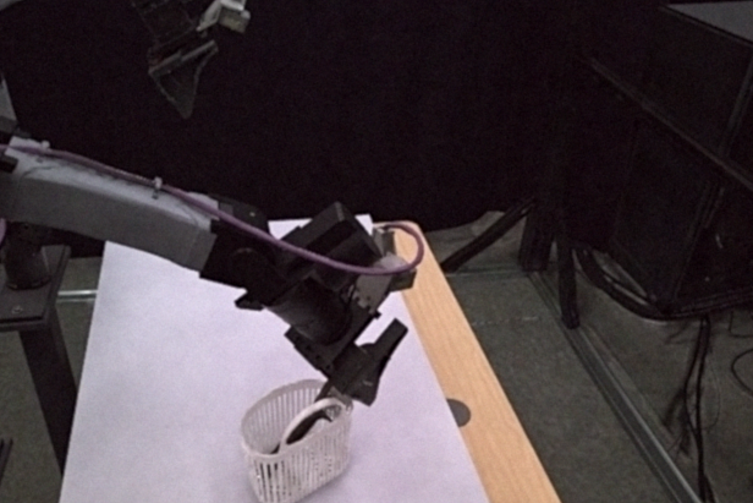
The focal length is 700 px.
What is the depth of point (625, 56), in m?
2.196
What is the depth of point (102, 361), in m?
1.009
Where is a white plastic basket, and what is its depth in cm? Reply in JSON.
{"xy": [270, 499], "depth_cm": 80.5}
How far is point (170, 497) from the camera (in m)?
0.819
